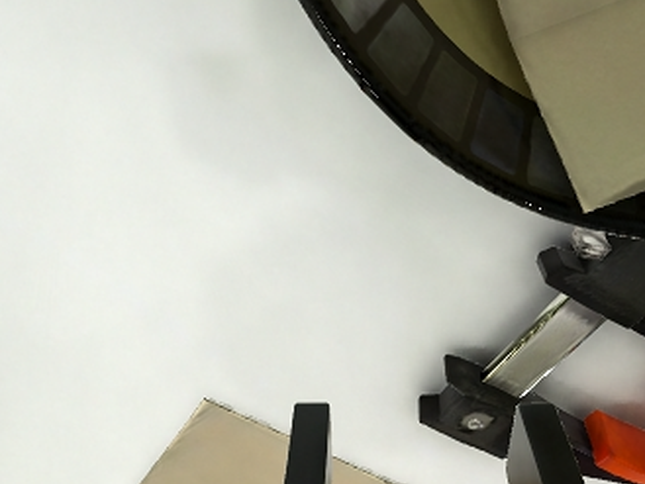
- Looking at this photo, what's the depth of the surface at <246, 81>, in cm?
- 18.1cm.
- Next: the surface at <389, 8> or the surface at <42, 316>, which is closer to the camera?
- I'd say the surface at <389, 8>.
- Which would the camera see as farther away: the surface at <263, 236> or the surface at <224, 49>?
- the surface at <263, 236>
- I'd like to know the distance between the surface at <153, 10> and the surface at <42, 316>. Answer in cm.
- ~12.6cm
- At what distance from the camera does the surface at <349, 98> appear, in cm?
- Close to 18.1cm.
